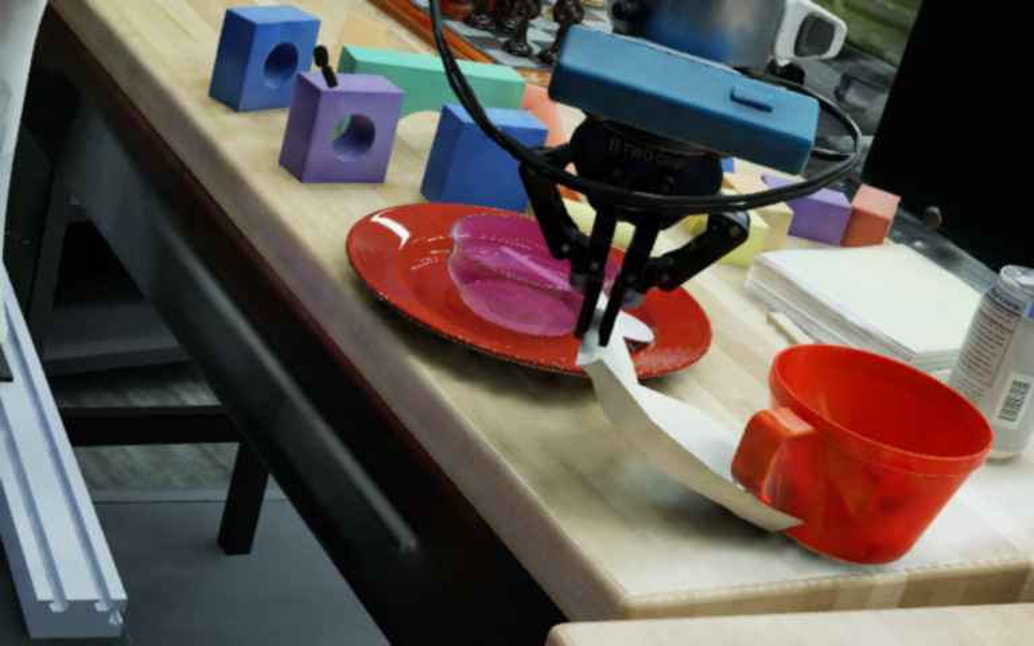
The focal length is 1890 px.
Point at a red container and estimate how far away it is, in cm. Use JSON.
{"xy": [824, 451], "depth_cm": 105.0}
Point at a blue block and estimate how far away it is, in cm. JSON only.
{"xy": [268, 76], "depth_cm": 154.9}
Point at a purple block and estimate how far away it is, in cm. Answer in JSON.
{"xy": [345, 163], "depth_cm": 142.6}
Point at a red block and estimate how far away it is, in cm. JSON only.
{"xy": [874, 221], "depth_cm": 159.5}
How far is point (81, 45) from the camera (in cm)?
173.6
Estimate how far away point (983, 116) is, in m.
2.164
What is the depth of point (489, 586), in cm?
112.0
